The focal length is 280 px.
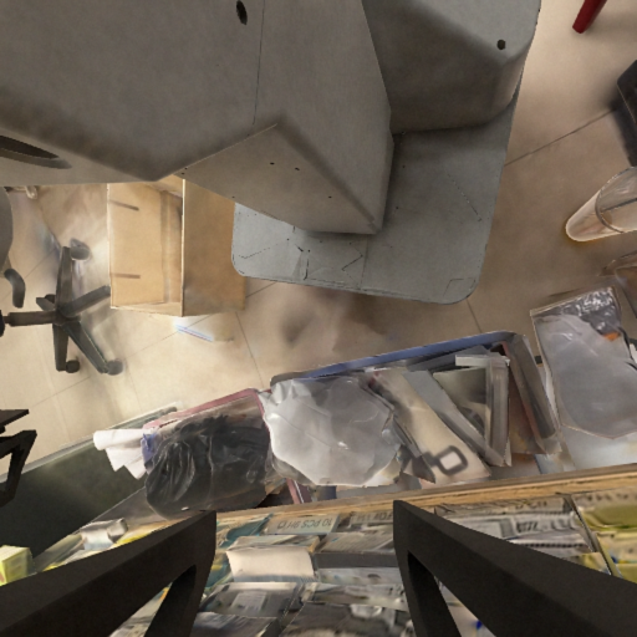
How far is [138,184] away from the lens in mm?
828

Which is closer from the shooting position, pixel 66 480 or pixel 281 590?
pixel 281 590

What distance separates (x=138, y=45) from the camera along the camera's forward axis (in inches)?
3.61

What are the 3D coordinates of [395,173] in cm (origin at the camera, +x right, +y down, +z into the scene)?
(13.1, -24.9, 47.4)

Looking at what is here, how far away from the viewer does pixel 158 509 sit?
19.71 inches

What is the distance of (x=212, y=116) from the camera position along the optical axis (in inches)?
4.80

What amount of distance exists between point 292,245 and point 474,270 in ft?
1.09

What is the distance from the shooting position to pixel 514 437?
0.40m

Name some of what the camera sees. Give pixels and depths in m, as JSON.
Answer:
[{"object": "blue basket", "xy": [458, 346], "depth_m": 0.415}, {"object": "pink basket", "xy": [227, 404], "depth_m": 0.616}, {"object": "flat beige packet", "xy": [431, 442], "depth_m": 0.431}, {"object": "clear cup", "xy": [613, 210], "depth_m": 0.435}]

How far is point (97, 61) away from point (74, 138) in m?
0.02

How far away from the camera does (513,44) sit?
0.30m

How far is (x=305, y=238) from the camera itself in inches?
21.65

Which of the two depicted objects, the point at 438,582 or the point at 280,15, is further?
the point at 438,582

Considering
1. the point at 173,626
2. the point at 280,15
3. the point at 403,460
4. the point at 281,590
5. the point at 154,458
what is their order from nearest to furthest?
the point at 173,626 < the point at 280,15 < the point at 281,590 < the point at 403,460 < the point at 154,458

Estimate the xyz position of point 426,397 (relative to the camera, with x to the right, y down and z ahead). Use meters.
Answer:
(0.164, 0.120, 0.421)

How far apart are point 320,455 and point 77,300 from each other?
4.032 ft

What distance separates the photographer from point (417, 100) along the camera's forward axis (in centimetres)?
37.9

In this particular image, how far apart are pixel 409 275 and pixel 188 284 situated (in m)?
0.54
